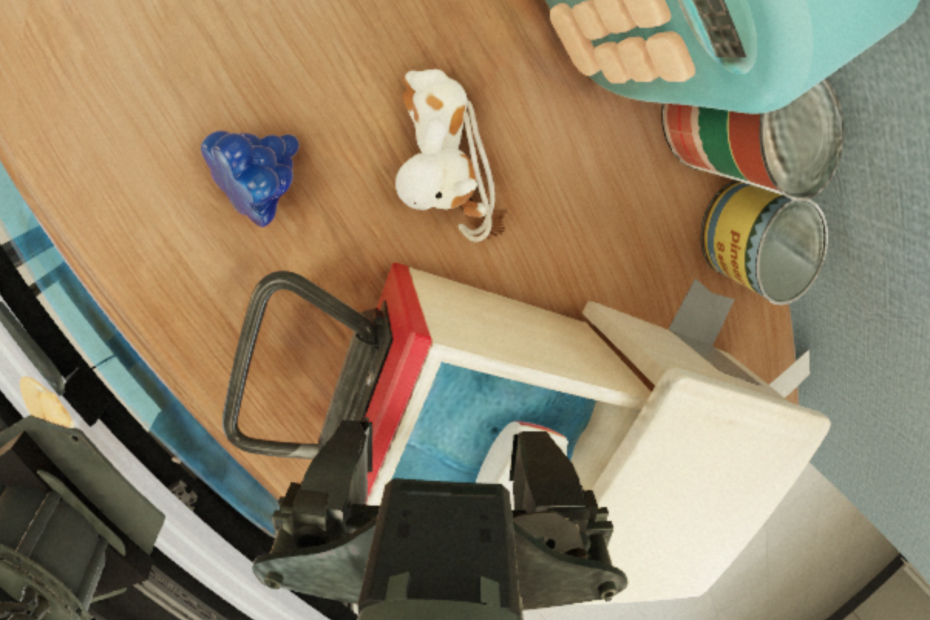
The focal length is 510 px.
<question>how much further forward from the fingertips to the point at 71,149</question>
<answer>7.1 centimetres forward.</answer>
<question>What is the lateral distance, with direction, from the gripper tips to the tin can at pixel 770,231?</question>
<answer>17.6 centimetres to the right.</answer>
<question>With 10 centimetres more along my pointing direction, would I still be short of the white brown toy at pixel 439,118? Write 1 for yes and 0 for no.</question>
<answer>0</answer>
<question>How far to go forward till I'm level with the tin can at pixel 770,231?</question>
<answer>Around 7.7 centimetres forward.</answer>
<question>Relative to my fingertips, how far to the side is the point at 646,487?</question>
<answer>Close to 9.6 centimetres to the right.</answer>
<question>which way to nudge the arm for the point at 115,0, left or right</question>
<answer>That's left.</answer>
